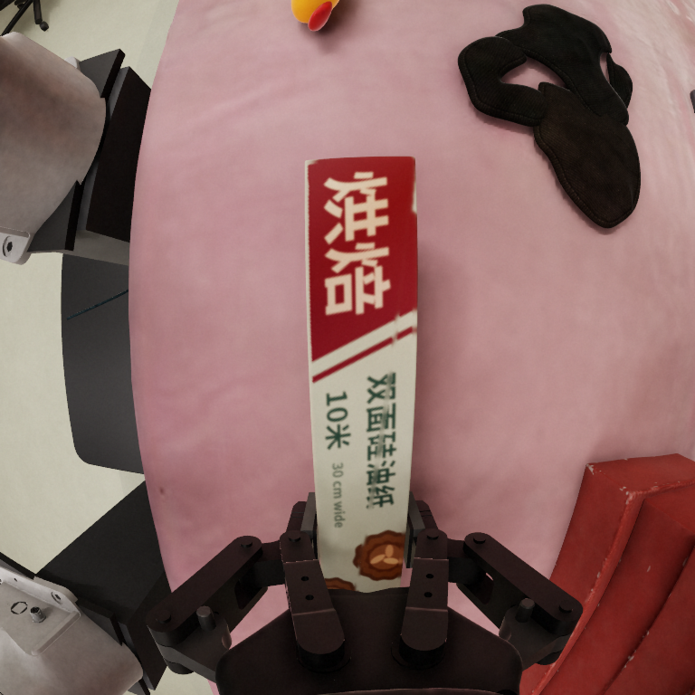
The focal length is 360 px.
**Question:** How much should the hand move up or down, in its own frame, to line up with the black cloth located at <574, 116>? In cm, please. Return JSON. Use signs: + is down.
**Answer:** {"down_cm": -23.6}

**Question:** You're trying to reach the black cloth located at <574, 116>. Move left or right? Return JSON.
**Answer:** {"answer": "right"}

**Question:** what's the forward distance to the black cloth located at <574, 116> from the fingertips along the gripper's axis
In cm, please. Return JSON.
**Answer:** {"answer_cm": 3.2}

